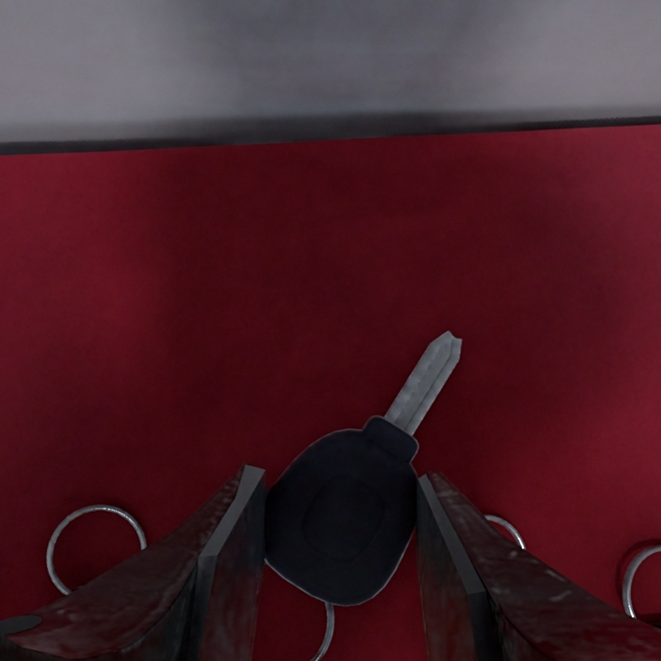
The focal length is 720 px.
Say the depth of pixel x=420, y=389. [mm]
150 mm

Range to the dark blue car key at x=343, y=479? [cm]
14.4 cm

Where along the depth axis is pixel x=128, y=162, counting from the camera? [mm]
187 mm

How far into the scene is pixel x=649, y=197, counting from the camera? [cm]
19.2 cm

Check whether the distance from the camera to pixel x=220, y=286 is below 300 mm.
Yes

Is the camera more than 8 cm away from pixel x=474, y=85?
Yes

